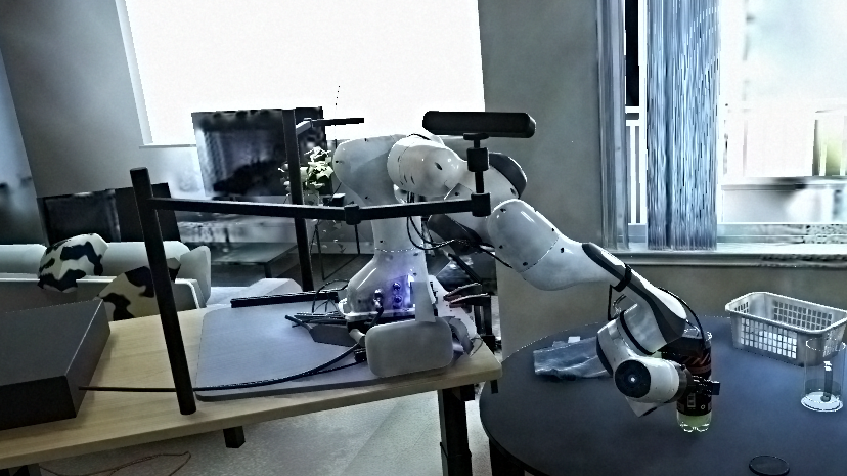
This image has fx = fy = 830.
camera depth of the white plastic basket located at <756, 337> (metres):
2.35
the clear mug located at <821, 383> distance to camera (metres):
1.90
